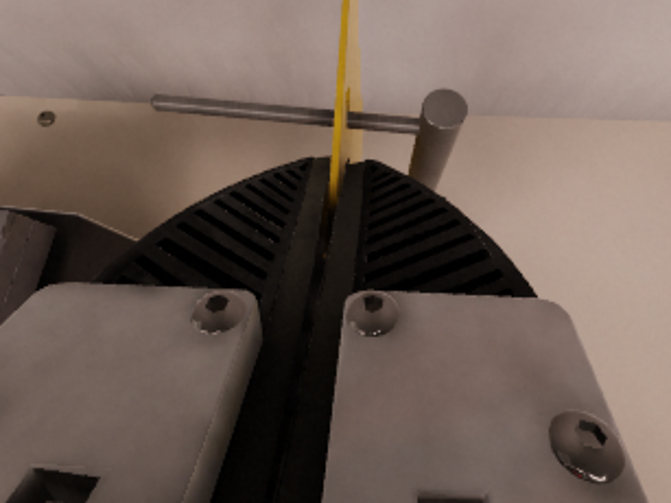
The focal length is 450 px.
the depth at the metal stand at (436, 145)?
Roughly 0.122 m from the viewpoint.
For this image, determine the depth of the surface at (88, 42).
Roughly 0.283 m from the viewpoint.
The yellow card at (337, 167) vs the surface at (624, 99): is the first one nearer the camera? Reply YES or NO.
YES
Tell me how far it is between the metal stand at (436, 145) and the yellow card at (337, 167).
Approximately 0.034 m.
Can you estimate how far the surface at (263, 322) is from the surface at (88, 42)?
They're about 0.296 m apart.
